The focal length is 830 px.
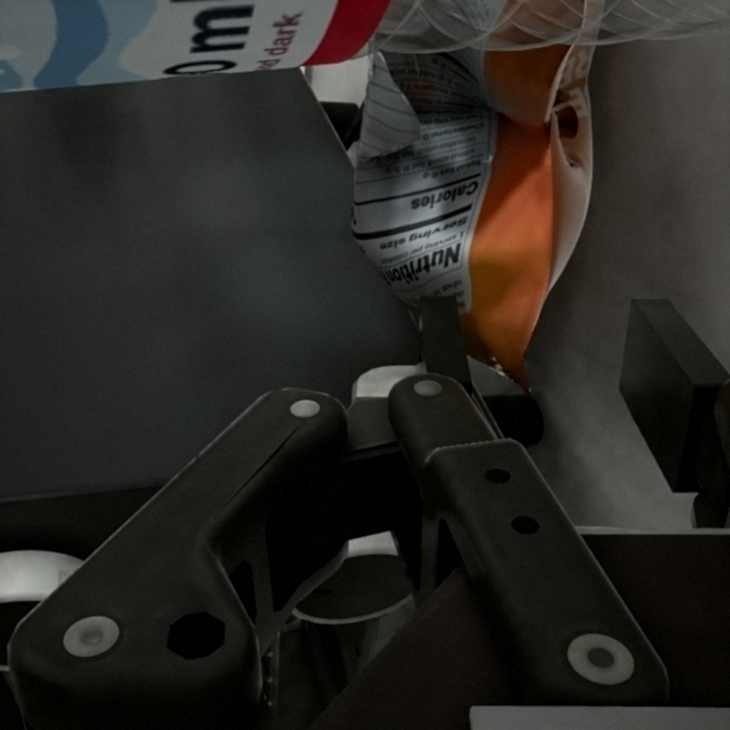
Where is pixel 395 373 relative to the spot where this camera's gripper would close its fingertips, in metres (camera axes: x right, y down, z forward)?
(-0.030, 0.007, -0.030)

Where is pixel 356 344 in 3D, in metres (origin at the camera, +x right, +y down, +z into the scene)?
(-0.002, -0.006, 0.249)

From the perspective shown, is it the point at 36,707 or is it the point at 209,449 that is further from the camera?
the point at 209,449

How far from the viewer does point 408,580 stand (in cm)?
12.3

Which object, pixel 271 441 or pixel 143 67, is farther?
pixel 271 441

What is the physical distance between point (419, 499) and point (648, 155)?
4.32 inches

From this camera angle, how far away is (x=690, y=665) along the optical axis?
79 mm

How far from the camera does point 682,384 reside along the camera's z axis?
0.14 m

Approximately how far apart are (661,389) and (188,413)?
0.421ft

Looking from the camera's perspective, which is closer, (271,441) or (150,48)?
(150,48)

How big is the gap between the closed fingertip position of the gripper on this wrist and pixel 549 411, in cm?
8.9

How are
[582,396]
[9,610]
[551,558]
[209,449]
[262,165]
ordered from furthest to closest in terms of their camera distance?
[262,165] → [582,396] → [9,610] → [209,449] → [551,558]

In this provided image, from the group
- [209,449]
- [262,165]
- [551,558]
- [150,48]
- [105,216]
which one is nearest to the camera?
[150,48]

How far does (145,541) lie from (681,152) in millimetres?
142

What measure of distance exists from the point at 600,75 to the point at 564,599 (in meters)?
0.16

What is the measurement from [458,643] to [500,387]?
206 mm

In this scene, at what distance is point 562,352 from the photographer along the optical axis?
240mm

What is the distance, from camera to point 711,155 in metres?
0.17

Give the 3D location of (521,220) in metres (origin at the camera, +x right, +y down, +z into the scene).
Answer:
(0.032, -0.030, 0.169)

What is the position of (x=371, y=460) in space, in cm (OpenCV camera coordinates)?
(0.1, 1.3, 11.7)

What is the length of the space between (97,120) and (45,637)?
0.917 feet

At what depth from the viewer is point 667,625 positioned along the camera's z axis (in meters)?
0.08

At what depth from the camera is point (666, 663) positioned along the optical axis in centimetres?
7.9

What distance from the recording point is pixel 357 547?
21.6 centimetres

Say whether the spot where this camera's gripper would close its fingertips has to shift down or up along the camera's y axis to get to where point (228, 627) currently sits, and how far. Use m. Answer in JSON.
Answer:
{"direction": "down", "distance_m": 0.031}

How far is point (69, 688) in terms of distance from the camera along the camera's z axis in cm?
7.5

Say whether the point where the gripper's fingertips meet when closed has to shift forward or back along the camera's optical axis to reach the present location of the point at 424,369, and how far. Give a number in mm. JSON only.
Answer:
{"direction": "back", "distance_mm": 30}
